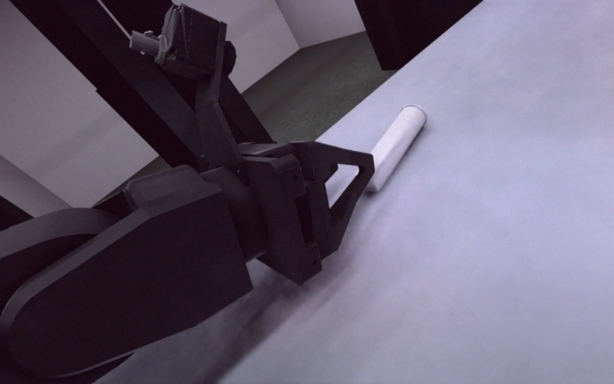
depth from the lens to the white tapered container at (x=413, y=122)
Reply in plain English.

The depth is 24 centimeters.

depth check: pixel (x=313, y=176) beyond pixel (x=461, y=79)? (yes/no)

No.

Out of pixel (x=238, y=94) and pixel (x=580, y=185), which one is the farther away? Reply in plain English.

I'd go with pixel (x=238, y=94).

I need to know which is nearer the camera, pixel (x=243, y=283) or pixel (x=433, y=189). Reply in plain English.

Pixel (x=243, y=283) sits closer.

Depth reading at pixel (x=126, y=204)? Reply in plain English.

About 16 centimeters.

